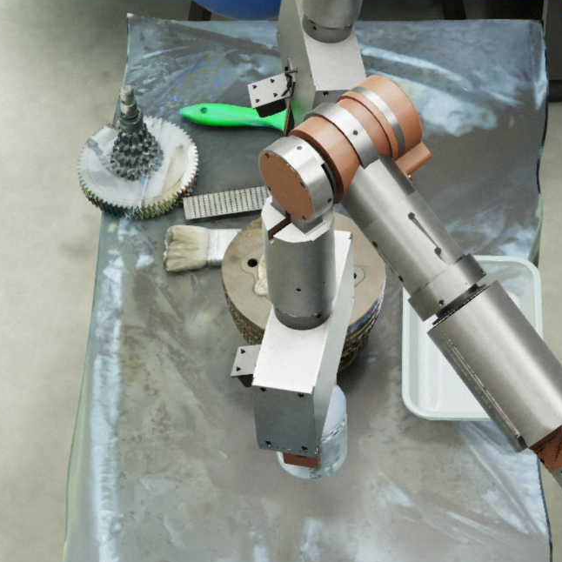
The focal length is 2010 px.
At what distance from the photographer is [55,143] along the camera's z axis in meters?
2.81

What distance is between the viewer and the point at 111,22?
2.94 m

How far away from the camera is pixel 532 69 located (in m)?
1.91

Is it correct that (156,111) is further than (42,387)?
No

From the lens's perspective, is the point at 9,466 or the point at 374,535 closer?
the point at 374,535

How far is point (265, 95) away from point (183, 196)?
0.537ft

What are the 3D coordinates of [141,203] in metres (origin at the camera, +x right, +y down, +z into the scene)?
(-0.126, -0.070, 1.810)

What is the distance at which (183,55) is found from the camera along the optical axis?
1.94 metres

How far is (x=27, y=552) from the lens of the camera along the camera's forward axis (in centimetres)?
241.8

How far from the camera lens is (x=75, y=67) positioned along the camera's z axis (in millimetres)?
2892

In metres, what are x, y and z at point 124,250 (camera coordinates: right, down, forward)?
(-0.140, -0.027, 1.801)

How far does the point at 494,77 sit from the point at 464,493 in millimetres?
456

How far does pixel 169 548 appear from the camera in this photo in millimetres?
1617

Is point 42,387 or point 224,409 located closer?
point 224,409

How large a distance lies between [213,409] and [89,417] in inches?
4.16

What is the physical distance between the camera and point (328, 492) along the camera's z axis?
1642mm

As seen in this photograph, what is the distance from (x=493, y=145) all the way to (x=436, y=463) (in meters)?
0.35
